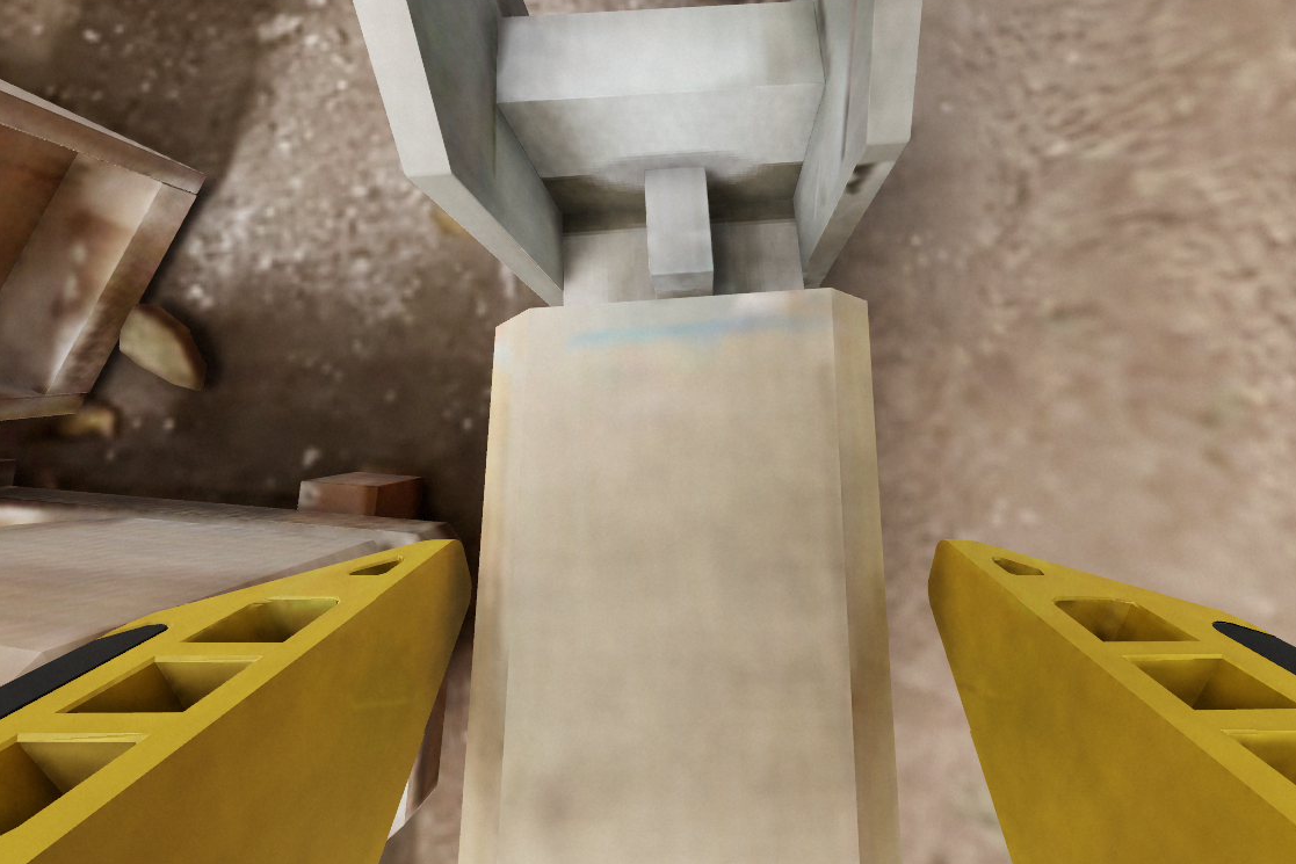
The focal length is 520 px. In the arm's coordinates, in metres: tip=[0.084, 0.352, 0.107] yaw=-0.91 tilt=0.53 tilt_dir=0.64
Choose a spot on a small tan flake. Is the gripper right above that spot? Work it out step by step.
Small tan flake: at (163, 340)
Spot straight below the gripper: (699, 502)
Error right in the image ≈ -0.188 m
Error up in the image ≈ 0.051 m
Image right, in the arm's axes = (cos(yaw), sin(yaw)) = (cos(-0.91), sin(-0.91)) = (0.614, -0.790)
Image up, in the arm's axes = (-sin(yaw), cos(yaw)) = (0.790, 0.614)
Move = error right × image right + error up × image up = -0.188 × (0.614, -0.790) + 0.051 × (0.790, 0.614) = (-0.075, 0.180) m
New position = tip + move = (0.084, 0.352) + (-0.075, 0.180) = (0.009, 0.532) m
Distance to move = √((-0.075)² + 0.180²) = 0.195 m
Lined up (within 0.02 m)? 0.195 ≥ 0.02, so no
